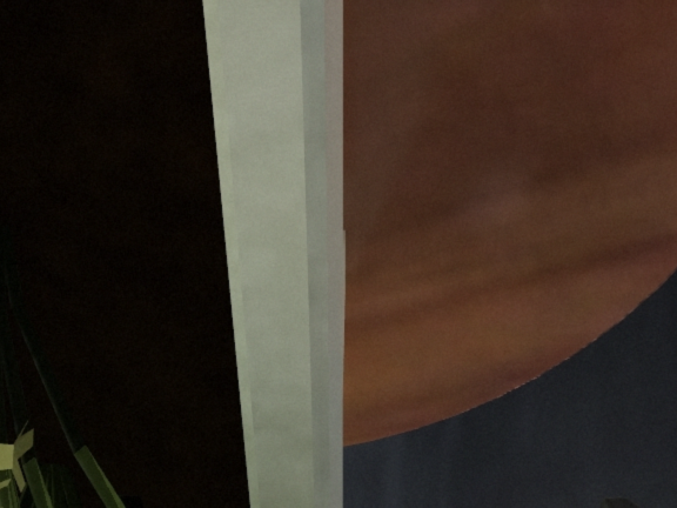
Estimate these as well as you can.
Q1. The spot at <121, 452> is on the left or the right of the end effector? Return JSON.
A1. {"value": "left"}

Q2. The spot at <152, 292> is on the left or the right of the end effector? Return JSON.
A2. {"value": "left"}

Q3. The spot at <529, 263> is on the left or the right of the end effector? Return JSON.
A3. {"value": "right"}

